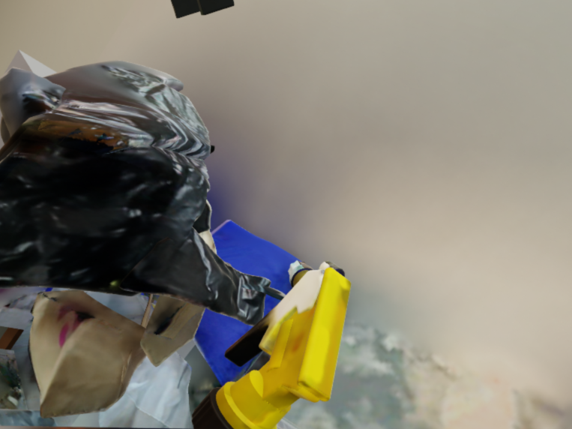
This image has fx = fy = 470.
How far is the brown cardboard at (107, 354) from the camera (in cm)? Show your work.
Physical size ≈ 14.4 cm
Edge pixels: (28, 354), (172, 354)
Size in the image = 172 - 28 = 144 px
Depth = focal length × physical size / size in the image = 470 × 14.4 / 144 = 47.0 cm
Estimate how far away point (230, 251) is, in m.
0.657
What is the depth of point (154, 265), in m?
0.369
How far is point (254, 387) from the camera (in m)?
0.197
